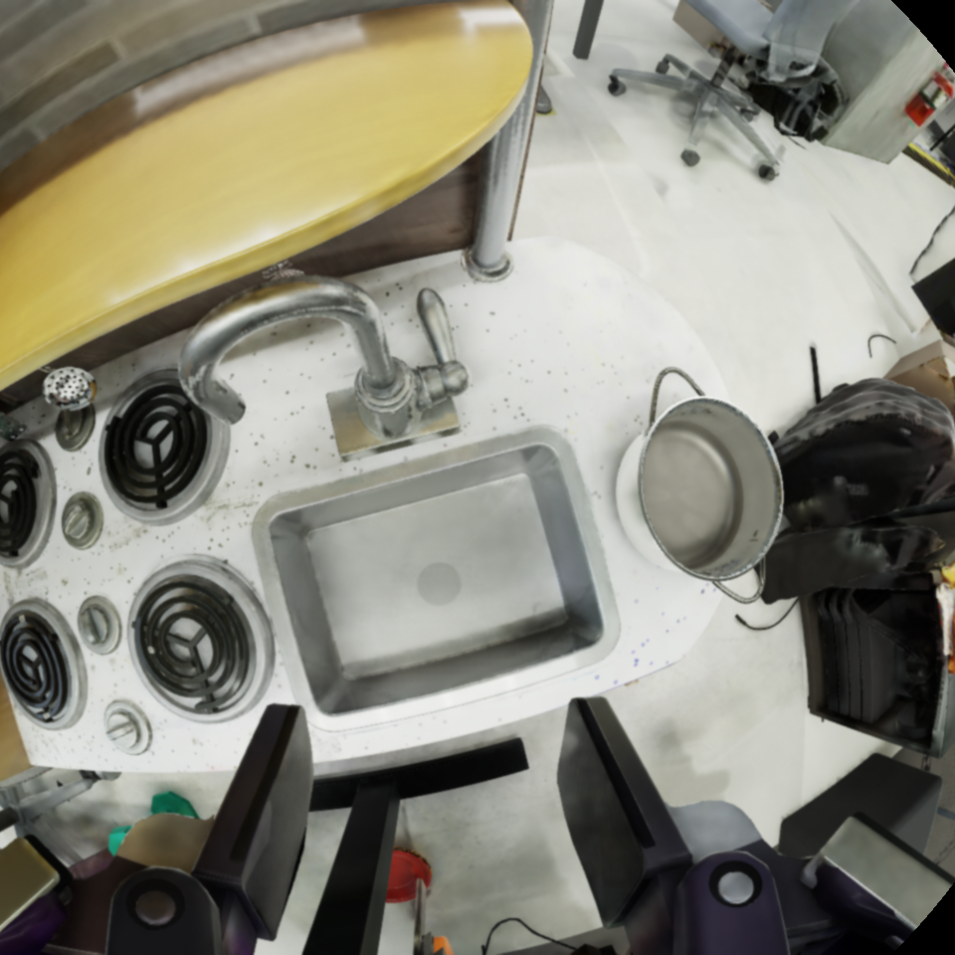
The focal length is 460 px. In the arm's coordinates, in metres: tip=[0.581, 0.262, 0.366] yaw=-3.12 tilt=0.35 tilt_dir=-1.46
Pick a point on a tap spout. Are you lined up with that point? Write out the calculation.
Tap spout: pixel (206, 390)
Going straight down, the gripper lands at: (434, 590)
Error right in the image ~ -0.101 m
Error up in the image ~ 0.102 m
Image right, in the arm's axes = (cos(yaw), sin(yaw)) = (cos(-3.12), sin(-3.12)) = (-1.000, -0.022)
Image up, in the arm's axes = (-sin(yaw), cos(yaw)) = (0.022, -1.000)
Move = error right * image right + error up * image up = -0.101 * (-1.000, -0.022) + 0.102 * (0.022, -1.000) = (0.103, -0.100) m
Target = tip + move = (0.581, 0.262) + (0.103, -0.100) = (0.684, 0.162) m
Length of the move = sqrt(0.103**2 + (-0.100)**2) = 0.144 m
Lined up (within 0.02 m)? 0.144 >= 0.02, so no
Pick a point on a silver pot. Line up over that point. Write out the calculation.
Silver pot: pixel (705, 467)
Going straight down, the gripper lands at: (434, 590)
Error right in the image ~ 0.226 m
Error up in the image ~ 0.096 m
Image right, in the arm's axes = (cos(yaw), sin(yaw)) = (cos(-3.12), sin(-3.12)) = (-1.000, -0.022)
Image up, in the arm's axes = (-sin(yaw), cos(yaw)) = (0.022, -1.000)
Move = error right * image right + error up * image up = 0.226 * (-1.000, -0.022) + 0.096 * (0.022, -1.000) = (-0.224, -0.101) m
Target = tip + move = (0.581, 0.262) + (-0.224, -0.101) = (0.357, 0.161) m
Length of the move = sqrt((-0.224)**2 + (-0.101)**2) = 0.246 m
Lined up before the move (within 0.02 m)? 0.246 >= 0.02, so no
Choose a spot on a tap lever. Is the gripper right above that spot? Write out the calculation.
Tap lever: pixel (440, 386)
Going straight down, the gripper lands at: (434, 590)
Error right in the image ~ 0.004 m
Error up in the image ~ 0.140 m
Image right, in the arm's axes = (cos(yaw), sin(yaw)) = (cos(-3.12), sin(-3.12)) = (-1.000, -0.022)
Image up, in the arm's axes = (-sin(yaw), cos(yaw)) = (0.022, -1.000)
Move = error right * image right + error up * image up = 0.004 * (-1.000, -0.022) + 0.140 * (0.022, -1.000) = (-0.001, -0.140) m
Target = tip + move = (0.581, 0.262) + (-0.001, -0.140) = (0.580, 0.122) m
Length of the move = sqrt((-0.001)**2 + (-0.140)**2) = 0.140 m
Lined up (within 0.02 m)? 0.140 >= 0.02, so no
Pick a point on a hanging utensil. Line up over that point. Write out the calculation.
Hanging utensil: pixel (83, 400)
Going straight down, the gripper lands at: (434, 590)
Error right in the image ~ -0.279 m
Error up in the image ~ 0.142 m
Image right, in the arm's axes = (cos(yaw), sin(yaw)) = (cos(-3.12), sin(-3.12)) = (-1.000, -0.022)
Image up, in the arm's axes = (-sin(yaw), cos(yaw)) = (0.022, -1.000)
Move = error right * image right + error up * image up = -0.279 * (-1.000, -0.022) + 0.142 * (0.022, -1.000) = (0.282, -0.136) m
Target = tip + move = (0.581, 0.262) + (0.282, -0.136) = (0.863, 0.126) m
Length of the move = sqrt(0.282**2 + (-0.136)**2) = 0.313 m
Lined up before the move (within 0.02 m)? 0.313 >= 0.02, so no
